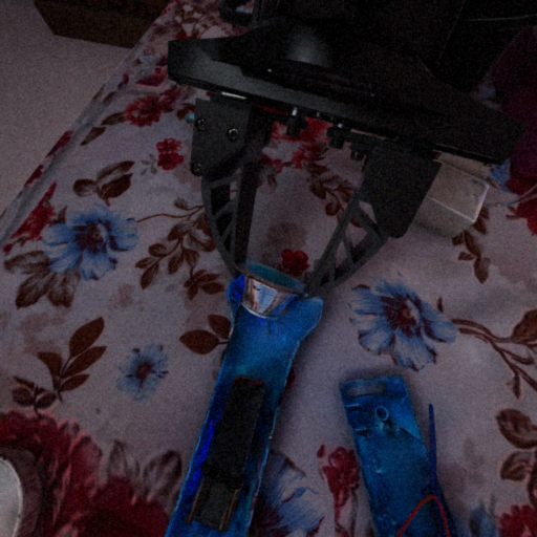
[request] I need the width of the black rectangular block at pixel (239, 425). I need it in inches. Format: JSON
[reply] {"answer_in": 0.7}
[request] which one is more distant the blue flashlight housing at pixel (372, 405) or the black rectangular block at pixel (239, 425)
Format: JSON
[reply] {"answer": "blue flashlight housing"}
